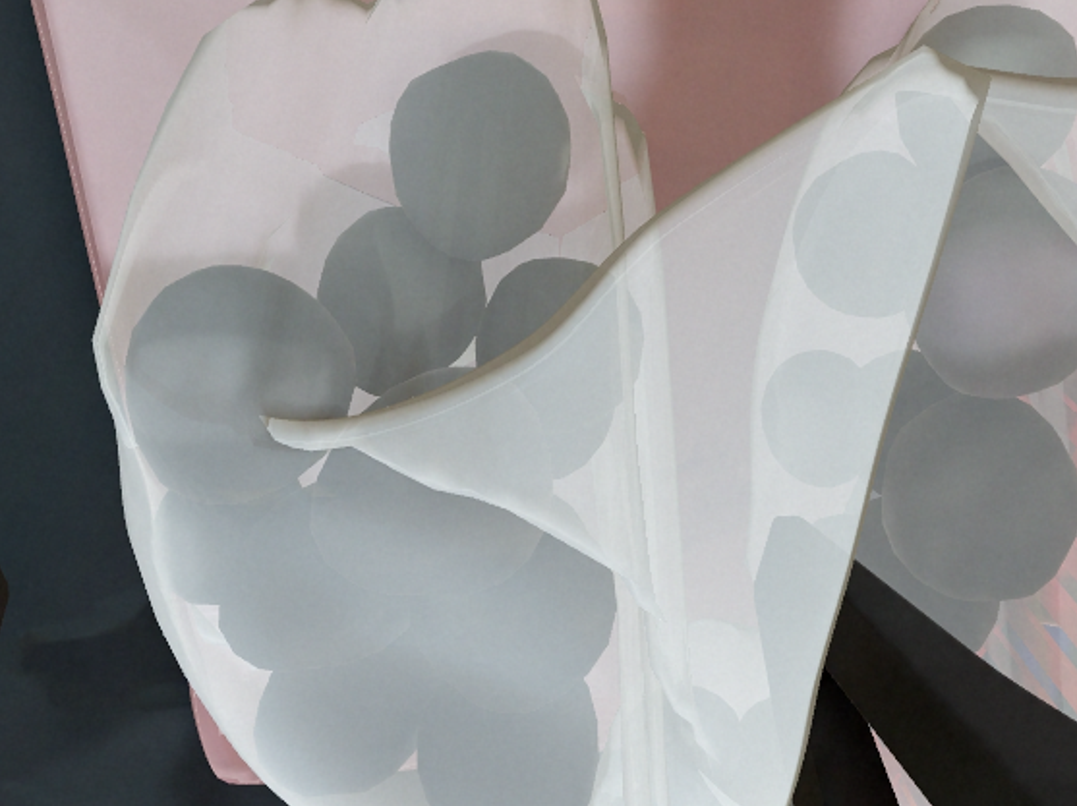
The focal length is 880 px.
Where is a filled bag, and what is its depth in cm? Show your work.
Pixel: (337, 466)
Edge pixels: (104, 294), (867, 505)
Span in the image = √((867 - 104)² + (505 - 294)²) = 792 px
Actual span ≈ 7.1 cm
Distance from the camera = focal length × actual span / span in the image = 880 × 7.1 / 792 = 7.9 cm
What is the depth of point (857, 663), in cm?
8.3
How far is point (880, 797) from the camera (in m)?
0.09
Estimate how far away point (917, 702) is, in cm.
7.3
